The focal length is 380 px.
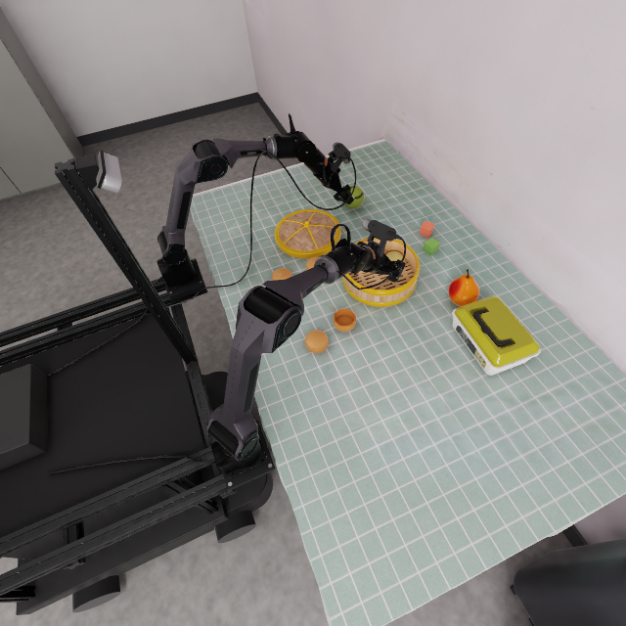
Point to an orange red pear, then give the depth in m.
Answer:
(467, 290), 1.004 m

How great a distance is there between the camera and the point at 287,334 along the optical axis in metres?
0.650

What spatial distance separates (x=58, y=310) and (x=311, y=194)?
1.650 m

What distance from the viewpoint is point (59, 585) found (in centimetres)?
114.7

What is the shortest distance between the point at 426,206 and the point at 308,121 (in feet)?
4.742

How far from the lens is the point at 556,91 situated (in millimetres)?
840

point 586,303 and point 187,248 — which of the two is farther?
point 187,248

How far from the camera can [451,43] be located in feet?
3.527

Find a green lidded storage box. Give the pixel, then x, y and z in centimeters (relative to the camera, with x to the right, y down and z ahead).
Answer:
[487,331], at (41.9, 4.3, 90.8)

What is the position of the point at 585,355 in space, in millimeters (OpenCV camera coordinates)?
(679, 106, 944)

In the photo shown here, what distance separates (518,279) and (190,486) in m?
1.094

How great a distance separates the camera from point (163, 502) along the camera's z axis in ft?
2.714

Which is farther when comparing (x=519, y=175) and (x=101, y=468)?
(x=519, y=175)

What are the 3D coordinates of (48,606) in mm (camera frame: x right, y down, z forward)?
(-924, 1027, 1322)

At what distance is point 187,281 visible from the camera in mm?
1163

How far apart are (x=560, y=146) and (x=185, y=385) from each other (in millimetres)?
1093

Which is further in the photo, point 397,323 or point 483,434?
point 397,323

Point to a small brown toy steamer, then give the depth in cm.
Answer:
(340, 318), 105.0 cm

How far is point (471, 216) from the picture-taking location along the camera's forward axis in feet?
4.096

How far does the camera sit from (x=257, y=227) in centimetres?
130.0
